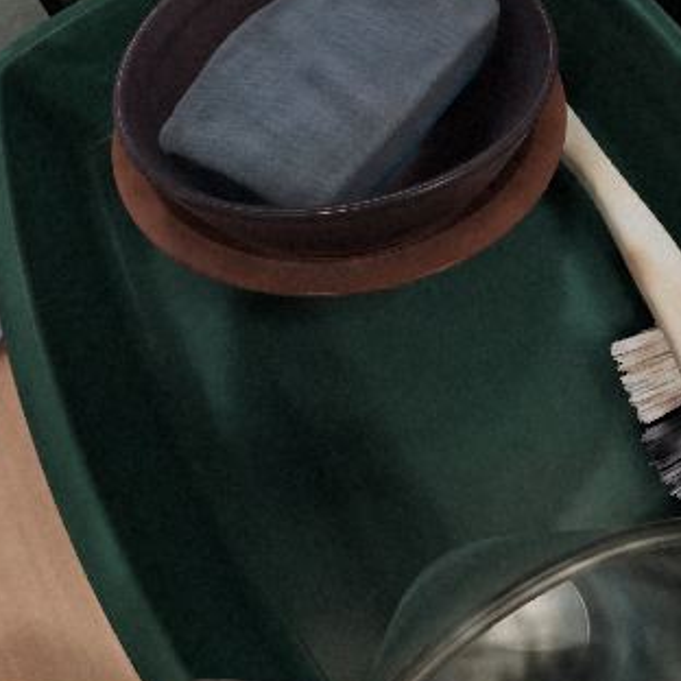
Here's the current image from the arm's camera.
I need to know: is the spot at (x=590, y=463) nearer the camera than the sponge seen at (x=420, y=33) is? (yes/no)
no
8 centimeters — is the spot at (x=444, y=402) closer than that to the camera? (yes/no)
no
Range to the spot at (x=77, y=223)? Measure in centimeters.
about 20.6 centimeters
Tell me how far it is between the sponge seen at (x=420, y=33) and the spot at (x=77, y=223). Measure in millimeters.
about 156 millimeters
